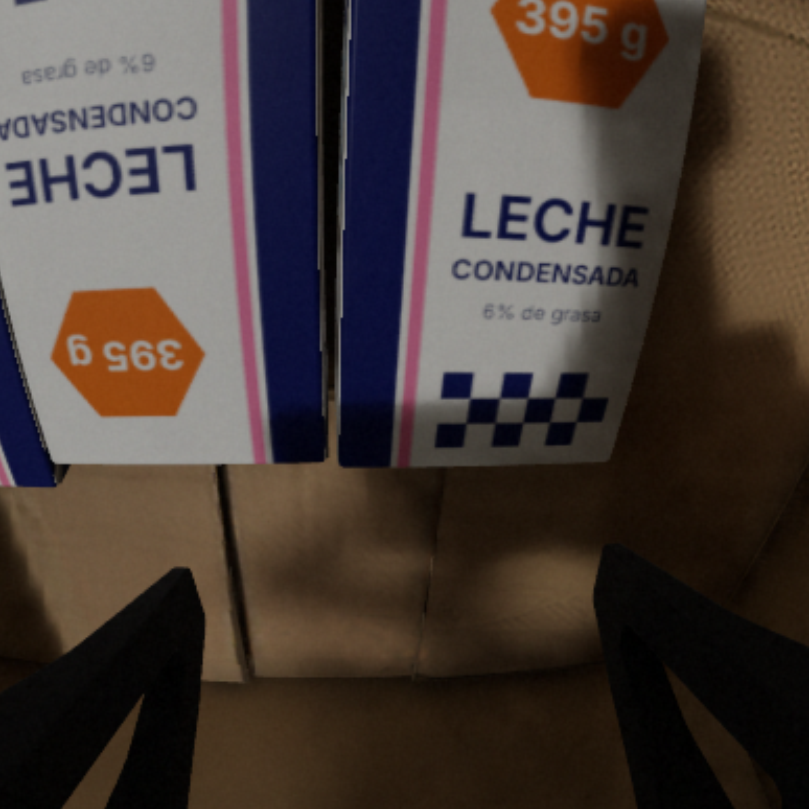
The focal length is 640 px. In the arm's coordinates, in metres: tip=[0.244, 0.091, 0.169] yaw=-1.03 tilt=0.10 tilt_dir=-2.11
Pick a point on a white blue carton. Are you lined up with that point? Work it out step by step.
White blue carton: pixel (532, 199)
Where the gripper would land: (372, 372)
Offset right in the picture ≈ 0.028 m
Offset up in the picture ≈ 0.058 m
Picture right, in the arm's axes = (cos(yaw), sin(yaw)) = (cos(-1.03), sin(-1.03)) = (0.515, -0.857)
Picture up, in the arm's axes = (-sin(yaw), cos(yaw)) = (0.857, 0.515)
Move = offset right × picture right + offset up × picture up = 0.028 × (0.515, -0.857) + 0.058 × (0.857, 0.515) = (0.064, 0.006) m
Goal = tip + move = (0.244, 0.091) + (0.064, 0.006) = (0.308, 0.097) m
Length of the move = √(0.064² + 0.006²) = 0.064 m
Lined up (within 0.02 m)? 0.064 ≥ 0.02, so no
